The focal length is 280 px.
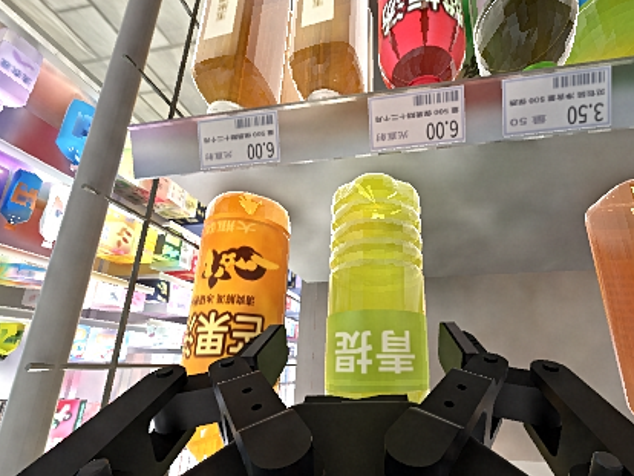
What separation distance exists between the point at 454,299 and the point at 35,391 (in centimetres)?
38.2

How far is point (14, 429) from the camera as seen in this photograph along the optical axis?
138 mm

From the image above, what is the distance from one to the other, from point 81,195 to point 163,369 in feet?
0.411

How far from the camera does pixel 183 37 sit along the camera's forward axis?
1.298m

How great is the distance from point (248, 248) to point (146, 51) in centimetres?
14.7

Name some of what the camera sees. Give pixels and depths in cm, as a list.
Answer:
- lime green bottle [375,221]: 17.2 cm
- corn tea bottle [323,29]: 23.3 cm

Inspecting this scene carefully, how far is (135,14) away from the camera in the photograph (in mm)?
245

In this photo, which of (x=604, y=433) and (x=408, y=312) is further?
(x=408, y=312)

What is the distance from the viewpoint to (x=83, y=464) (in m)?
0.065

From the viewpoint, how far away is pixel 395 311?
14.6 cm

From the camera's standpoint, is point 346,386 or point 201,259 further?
point 201,259

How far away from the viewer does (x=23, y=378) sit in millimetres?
147

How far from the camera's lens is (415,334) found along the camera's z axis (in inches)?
5.66

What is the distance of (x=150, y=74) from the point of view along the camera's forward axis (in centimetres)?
146.2

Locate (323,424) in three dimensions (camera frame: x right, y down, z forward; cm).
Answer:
(0.3, 4.9, 6.6)

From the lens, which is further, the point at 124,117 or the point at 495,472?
the point at 124,117

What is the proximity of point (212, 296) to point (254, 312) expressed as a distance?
28 mm

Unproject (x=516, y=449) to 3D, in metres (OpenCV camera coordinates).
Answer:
(0.241, 0.255, 0.251)
